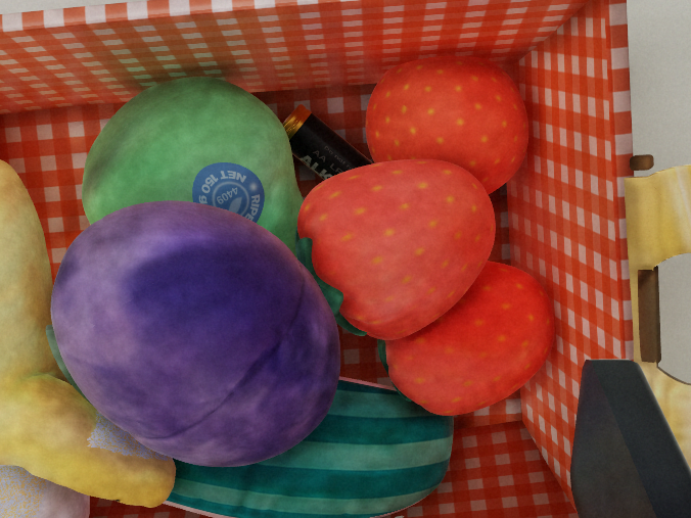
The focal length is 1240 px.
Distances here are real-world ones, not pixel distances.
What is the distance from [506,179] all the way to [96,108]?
13.6 cm

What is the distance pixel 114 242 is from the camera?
0.30m

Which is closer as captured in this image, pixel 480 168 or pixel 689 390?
pixel 689 390

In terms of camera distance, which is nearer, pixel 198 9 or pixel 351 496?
pixel 198 9

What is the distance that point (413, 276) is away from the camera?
33.2cm

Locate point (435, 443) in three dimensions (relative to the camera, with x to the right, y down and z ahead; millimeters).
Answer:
(28, 58, 389)

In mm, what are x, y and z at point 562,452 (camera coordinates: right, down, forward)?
(67, 59, 386)

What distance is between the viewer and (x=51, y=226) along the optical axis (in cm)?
41.3

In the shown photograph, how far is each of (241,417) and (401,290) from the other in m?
0.06

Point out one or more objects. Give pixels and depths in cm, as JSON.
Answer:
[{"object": "purple plush eggplant", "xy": [231, 299], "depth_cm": 30.1}, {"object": "plush strawberry", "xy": [352, 235], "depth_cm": 32.8}]

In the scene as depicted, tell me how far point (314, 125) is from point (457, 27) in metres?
0.07

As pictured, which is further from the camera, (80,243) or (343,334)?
(343,334)

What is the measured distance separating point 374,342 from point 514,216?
0.208ft

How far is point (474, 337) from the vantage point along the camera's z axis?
0.36 meters

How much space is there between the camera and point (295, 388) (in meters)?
0.32

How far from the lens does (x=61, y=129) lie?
40.7 centimetres

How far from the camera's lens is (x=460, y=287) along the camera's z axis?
0.34m

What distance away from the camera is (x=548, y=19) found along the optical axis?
337mm
